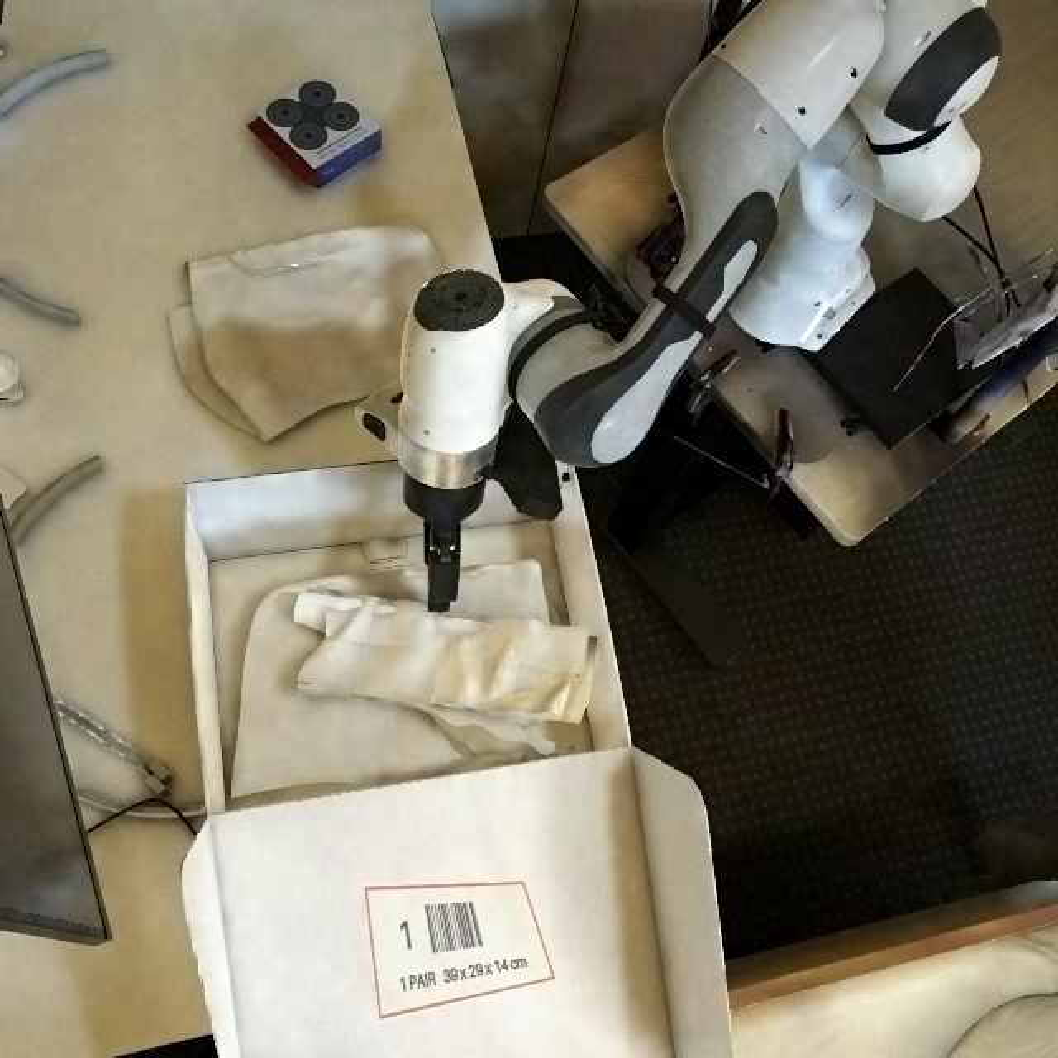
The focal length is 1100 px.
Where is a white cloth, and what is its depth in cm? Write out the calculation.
Pixel: (538, 676)
Endpoints: (306, 657), (588, 701)
Size in pixels = √((588 - 306)² + (701 - 657)²) = 285 px
Real size ≈ 27.6 cm
Depth = focal length × real size / size in pixels = 1100 × 27.6 / 285 = 106.5 cm
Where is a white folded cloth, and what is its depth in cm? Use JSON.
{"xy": [314, 290], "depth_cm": 132.3}
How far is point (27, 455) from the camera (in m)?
1.209
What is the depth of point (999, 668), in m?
2.301
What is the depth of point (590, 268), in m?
2.564
